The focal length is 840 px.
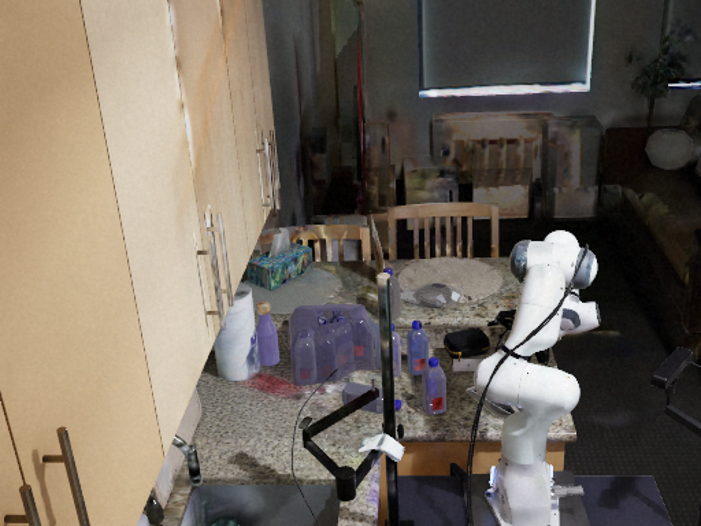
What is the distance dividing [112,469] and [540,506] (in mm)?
1204

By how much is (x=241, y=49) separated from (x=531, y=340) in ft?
3.353

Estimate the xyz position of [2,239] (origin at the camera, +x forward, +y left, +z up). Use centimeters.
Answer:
(88.9, 37.1, 2.5)

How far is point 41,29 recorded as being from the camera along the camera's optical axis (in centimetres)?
99.4

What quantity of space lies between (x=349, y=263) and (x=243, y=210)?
117.3cm

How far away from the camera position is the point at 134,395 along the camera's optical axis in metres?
1.285

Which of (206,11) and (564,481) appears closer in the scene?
(206,11)

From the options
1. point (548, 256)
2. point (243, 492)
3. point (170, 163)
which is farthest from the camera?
point (243, 492)

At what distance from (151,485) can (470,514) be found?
3.134ft

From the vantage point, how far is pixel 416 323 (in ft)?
8.649

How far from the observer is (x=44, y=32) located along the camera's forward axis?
1001 mm

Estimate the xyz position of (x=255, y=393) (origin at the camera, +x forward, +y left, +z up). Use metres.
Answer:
(2.654, 0.302, -0.415)

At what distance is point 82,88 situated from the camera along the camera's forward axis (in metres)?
1.112

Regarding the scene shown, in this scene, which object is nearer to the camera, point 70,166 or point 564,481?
point 70,166

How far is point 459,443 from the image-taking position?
2444 mm

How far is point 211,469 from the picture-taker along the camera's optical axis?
2.324 meters

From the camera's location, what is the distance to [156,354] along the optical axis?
54.92 inches
